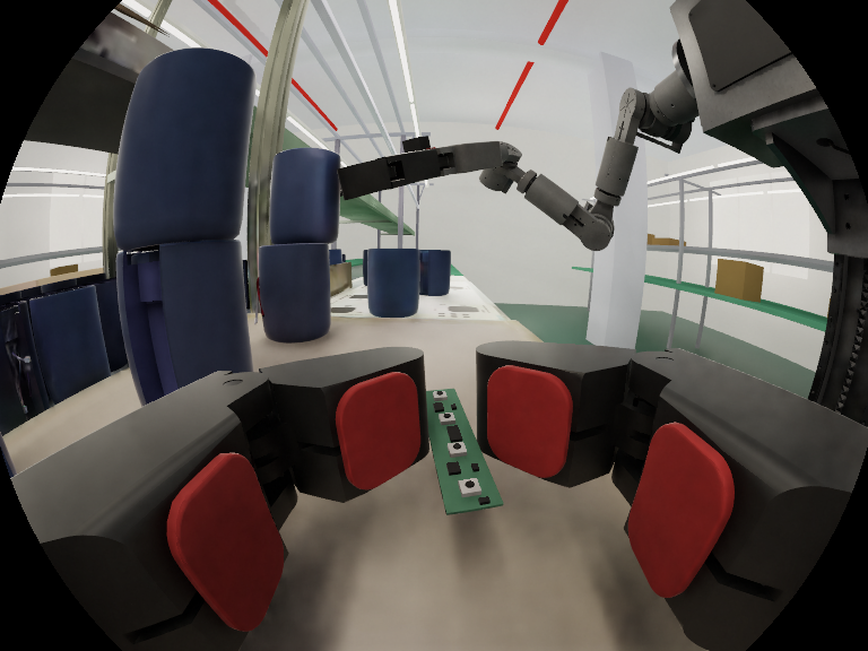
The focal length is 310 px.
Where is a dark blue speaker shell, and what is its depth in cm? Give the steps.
Location: (397, 298)
Opposite edges: (367, 283), (419, 283)
Span in pixels = 419 - 367 = 52 px
Actual span: about 8.6 cm
Distance = focal length * actual span / span in pixels = 310 * 8.6 / 52 = 51.3 cm
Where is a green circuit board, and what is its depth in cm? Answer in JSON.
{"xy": [465, 488], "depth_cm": 8.3}
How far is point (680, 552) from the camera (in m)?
0.032
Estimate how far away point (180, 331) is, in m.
0.124
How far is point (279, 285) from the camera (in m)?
0.312
